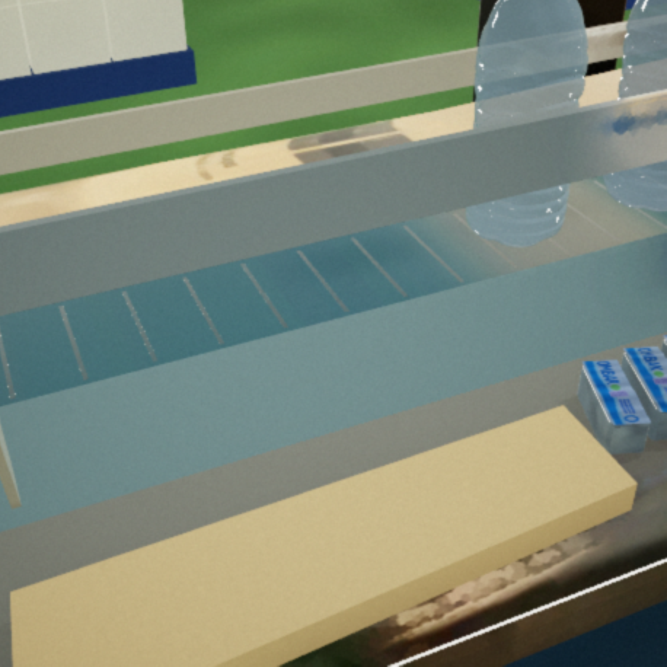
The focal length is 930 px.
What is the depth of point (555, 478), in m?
0.498
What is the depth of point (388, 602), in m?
0.445
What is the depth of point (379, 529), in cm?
47.2
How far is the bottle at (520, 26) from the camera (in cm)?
51.1
